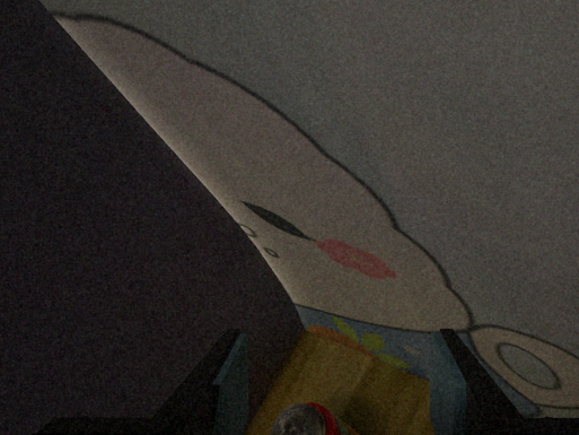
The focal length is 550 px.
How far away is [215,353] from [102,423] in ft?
0.16

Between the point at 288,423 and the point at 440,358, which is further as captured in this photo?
the point at 288,423

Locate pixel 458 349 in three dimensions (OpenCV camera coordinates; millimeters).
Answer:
(49, 39, 155)

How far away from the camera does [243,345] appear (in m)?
0.17

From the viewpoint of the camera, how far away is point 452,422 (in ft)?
0.46

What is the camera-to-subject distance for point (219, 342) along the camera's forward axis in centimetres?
16.8

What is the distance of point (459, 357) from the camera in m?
0.15

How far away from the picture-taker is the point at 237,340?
172 millimetres

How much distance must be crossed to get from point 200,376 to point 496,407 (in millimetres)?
73

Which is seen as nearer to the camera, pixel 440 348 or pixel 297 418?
pixel 440 348

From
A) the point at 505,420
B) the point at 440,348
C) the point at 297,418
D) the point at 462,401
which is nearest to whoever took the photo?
the point at 505,420

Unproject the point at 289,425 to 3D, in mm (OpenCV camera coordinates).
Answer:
(1, 179, 476)

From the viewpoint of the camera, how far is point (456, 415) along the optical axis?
0.449 ft

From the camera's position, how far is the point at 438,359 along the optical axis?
0.523ft

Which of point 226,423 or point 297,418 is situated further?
point 297,418

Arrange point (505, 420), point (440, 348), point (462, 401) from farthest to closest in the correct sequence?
point (440, 348) → point (462, 401) → point (505, 420)

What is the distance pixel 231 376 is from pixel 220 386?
0.046 feet

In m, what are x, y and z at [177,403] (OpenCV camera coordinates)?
(-0.025, 0.043, 0.130)

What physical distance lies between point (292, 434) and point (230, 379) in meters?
0.35

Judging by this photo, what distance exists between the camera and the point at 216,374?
148mm

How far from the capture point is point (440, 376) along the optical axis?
156 mm
